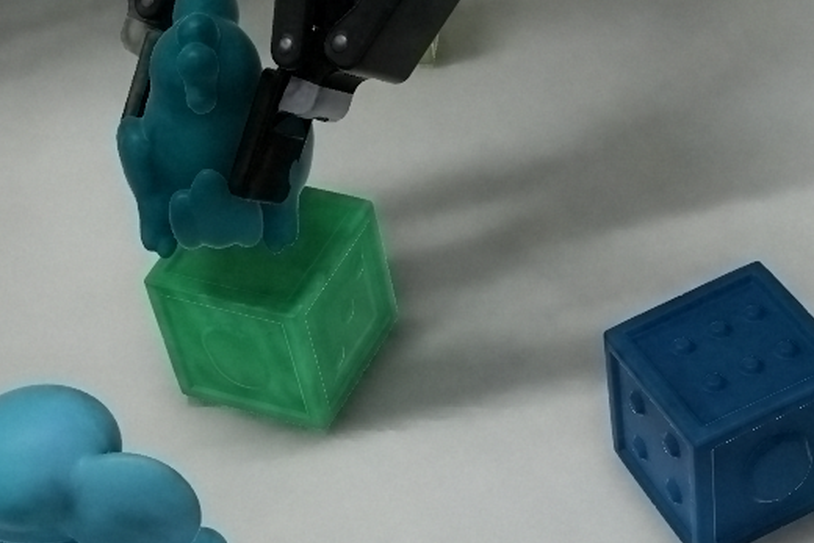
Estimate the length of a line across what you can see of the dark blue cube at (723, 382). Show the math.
Actual size ≈ 7.5 cm
Edge pixels: (680, 295), (793, 522)
Size in pixels = √((793 − 680)² + (522 − 295)²) = 254 px
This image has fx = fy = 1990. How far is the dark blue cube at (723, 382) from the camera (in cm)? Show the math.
Distance = focal length × actual size / size in pixels = 1990 × 7.5 / 254 = 58.8 cm
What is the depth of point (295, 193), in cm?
58.7
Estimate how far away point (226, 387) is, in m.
0.640
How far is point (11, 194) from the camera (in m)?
0.733
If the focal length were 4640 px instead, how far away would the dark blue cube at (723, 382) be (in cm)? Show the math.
Distance = focal length × actual size / size in pixels = 4640 × 7.5 / 254 = 137.0 cm
